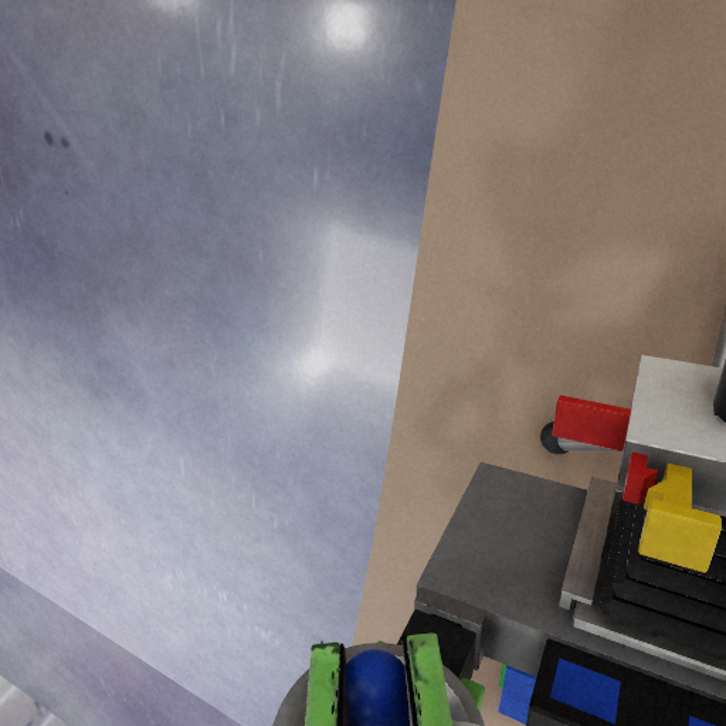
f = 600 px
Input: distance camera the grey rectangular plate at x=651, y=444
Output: 0.160 m.
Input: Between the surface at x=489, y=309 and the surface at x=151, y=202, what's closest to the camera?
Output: The surface at x=489, y=309.
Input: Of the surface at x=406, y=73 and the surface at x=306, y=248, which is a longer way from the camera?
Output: The surface at x=306, y=248.
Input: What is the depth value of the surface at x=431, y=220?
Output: 0.352 m.
